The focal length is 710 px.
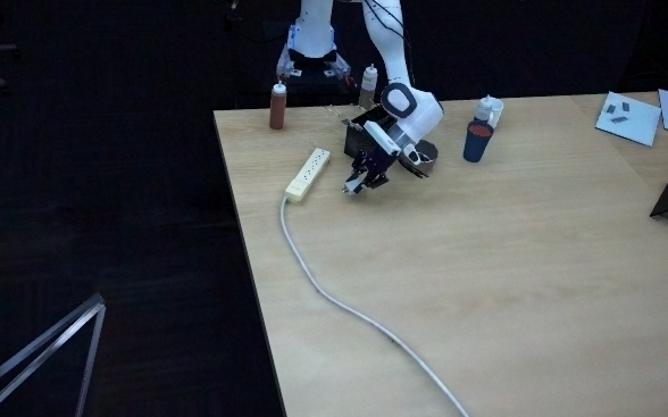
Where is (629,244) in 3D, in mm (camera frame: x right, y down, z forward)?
(893, 110, 2145)

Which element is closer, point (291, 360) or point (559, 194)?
point (291, 360)

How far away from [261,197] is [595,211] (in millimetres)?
1050

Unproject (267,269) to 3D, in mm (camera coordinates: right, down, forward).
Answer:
(-176, 162, 1881)

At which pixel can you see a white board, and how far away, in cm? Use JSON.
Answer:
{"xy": [644, 119], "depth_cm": 269.0}

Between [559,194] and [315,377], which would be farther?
[559,194]

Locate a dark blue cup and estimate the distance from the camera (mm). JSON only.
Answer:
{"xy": [473, 143], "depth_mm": 2304}

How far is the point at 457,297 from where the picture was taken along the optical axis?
1.895 meters

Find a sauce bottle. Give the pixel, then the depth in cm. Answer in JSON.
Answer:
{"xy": [278, 113], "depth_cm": 230.8}

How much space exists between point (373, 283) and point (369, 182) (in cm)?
32.7

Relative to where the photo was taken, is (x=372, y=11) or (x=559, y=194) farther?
(x=559, y=194)

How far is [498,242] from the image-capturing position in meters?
2.078

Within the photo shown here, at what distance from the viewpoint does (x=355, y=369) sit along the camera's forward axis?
1677 mm

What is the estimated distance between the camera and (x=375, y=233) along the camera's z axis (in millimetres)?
2041

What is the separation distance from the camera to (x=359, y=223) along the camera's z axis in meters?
2.065

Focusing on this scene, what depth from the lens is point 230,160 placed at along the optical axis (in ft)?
7.231

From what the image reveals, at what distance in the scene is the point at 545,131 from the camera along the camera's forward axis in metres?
2.557

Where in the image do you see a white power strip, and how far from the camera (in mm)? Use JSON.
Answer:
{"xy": [297, 185], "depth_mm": 2101}

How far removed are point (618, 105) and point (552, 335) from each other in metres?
1.284

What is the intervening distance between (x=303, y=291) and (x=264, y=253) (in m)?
0.166

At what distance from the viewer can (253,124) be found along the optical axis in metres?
2.364
